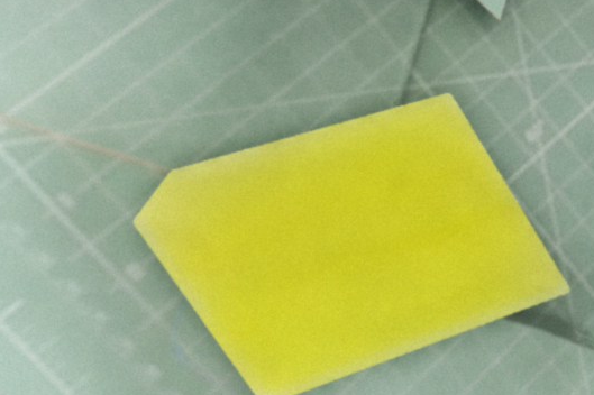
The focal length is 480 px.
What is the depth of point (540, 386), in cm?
14.9
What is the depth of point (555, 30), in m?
0.154
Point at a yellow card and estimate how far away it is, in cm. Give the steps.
Pixel: (426, 230)
Opposite edges: (187, 299), (504, 181)
Span in pixels = √((504 − 187)² + (299 − 181)²) = 338 px
Real span ≈ 9.8 cm
Depth = focal length × real span / span in pixels = 480 × 9.8 / 338 = 13.9 cm
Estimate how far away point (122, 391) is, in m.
0.128
